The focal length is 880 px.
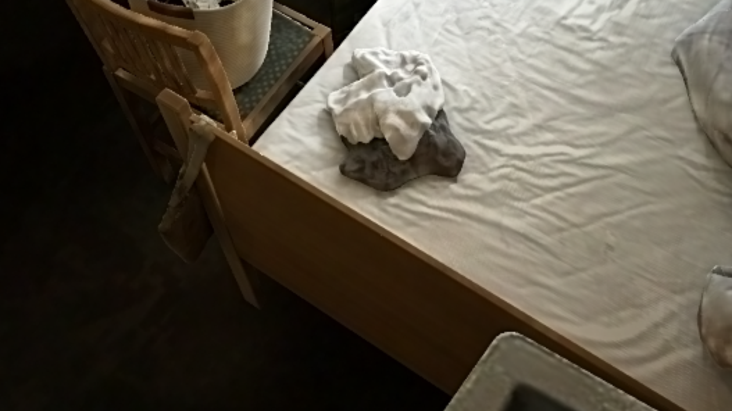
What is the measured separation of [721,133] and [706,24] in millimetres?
332

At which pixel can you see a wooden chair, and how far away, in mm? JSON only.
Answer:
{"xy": [131, 60], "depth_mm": 2304}

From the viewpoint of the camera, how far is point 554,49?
2.472 meters

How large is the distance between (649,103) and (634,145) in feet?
0.469

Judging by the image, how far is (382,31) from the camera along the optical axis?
8.256 ft

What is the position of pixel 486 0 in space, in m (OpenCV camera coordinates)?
(0.343, -0.588, 2.564)

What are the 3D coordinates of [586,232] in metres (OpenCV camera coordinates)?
(0.533, 0.065, 2.192)

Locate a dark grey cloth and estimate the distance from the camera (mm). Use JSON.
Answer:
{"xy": [377, 158], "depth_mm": 2267}

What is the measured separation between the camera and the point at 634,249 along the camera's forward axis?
2.167 m

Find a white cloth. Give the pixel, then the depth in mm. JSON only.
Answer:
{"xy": [386, 100], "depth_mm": 2274}

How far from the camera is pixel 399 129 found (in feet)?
7.384

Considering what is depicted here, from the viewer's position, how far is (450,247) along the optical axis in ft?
7.152

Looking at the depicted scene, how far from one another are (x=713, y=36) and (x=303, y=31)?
43.47 inches

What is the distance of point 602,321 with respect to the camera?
2.089m

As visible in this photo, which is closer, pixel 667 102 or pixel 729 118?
pixel 729 118

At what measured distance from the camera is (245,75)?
2423mm

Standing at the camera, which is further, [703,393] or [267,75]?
[267,75]

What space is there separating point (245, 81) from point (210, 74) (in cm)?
34.8

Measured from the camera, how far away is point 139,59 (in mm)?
2245

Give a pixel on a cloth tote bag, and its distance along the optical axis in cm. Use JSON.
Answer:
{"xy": [192, 236], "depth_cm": 235.6}

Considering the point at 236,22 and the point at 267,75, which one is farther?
the point at 267,75
